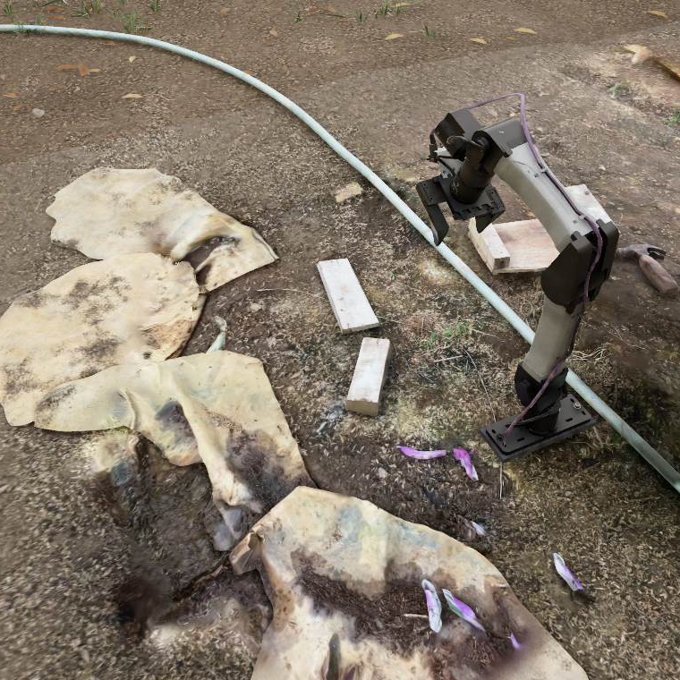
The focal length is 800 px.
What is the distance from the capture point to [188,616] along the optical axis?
1358 millimetres

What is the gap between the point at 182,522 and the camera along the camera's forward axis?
1484mm

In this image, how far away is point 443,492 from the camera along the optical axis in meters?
1.518

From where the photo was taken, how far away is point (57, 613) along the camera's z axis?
1349 mm

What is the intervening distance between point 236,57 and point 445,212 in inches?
46.80

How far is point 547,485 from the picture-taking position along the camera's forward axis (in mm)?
1520

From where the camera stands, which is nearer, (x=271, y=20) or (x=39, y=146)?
(x=39, y=146)

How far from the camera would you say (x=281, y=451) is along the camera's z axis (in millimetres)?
1578

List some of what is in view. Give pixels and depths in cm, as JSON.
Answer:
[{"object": "pale green hose", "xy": [378, 182], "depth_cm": 216.2}, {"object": "short thick wooden block", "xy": [368, 399], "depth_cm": 161.4}, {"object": "long pale wooden board", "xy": [341, 287], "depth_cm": 189.4}, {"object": "stained cream sheet", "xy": [170, 404], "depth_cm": 162.7}]

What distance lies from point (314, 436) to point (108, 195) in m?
1.022

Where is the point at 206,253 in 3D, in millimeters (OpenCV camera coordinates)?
(-338, -218, 2016)

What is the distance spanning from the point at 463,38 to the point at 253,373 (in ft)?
5.889

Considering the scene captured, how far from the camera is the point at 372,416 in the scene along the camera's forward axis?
1.645 metres

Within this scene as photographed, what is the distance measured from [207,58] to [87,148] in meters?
0.627

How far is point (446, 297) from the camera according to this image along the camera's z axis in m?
1.885

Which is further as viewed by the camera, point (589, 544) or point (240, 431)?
point (240, 431)

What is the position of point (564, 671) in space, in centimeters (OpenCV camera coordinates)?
(34.5, 50.9, 127.3)

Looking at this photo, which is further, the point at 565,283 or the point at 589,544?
the point at 589,544
